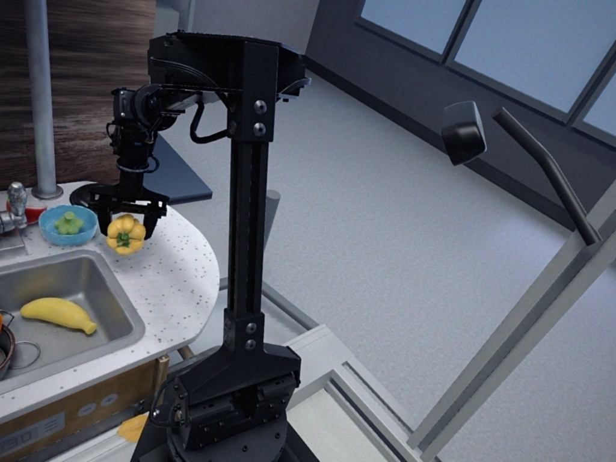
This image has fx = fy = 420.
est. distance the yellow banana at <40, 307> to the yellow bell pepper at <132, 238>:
15.5 centimeters
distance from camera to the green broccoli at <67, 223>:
61.5 centimeters
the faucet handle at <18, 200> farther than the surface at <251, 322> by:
23.0 centimeters
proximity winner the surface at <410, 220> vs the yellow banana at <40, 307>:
The yellow banana at <40, 307>
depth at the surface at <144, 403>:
58.8 centimeters
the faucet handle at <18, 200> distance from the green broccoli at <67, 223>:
7.8 centimeters
